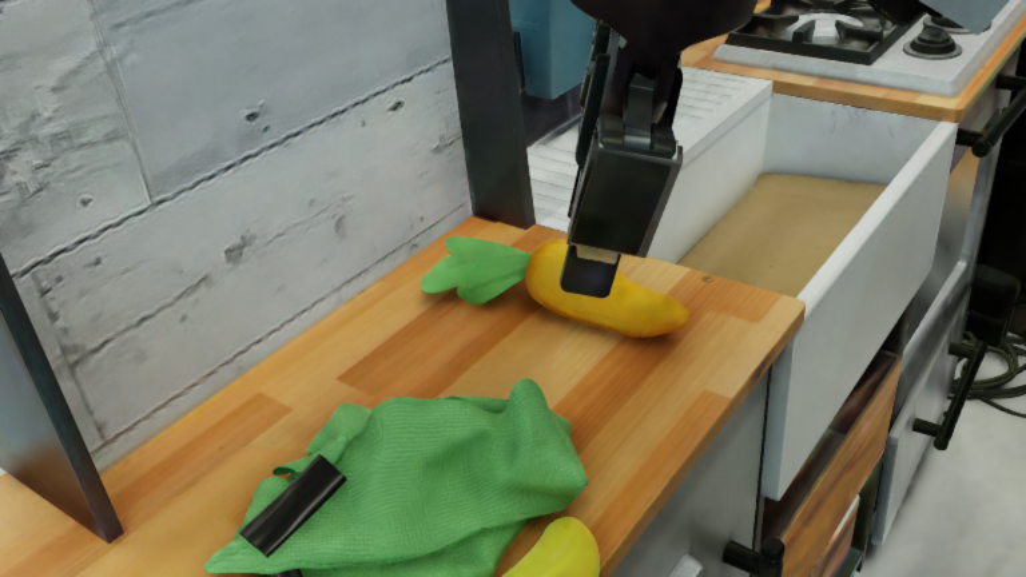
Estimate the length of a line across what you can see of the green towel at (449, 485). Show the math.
True size ≈ 15.7 cm
Edges: (245, 513), (582, 467)
Size in the image = √((582 − 245)² + (513 − 467)²) = 340 px
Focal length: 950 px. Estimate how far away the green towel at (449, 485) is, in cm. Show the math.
Distance from the camera = focal length × true size / size in the image = 950 × 15.7 / 340 = 43.9 cm
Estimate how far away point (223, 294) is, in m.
0.523
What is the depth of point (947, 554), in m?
1.108
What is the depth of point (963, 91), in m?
0.811
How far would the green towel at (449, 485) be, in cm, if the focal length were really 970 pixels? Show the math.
Distance from the camera = focal length × true size / size in the image = 970 × 15.7 / 340 = 44.8 cm
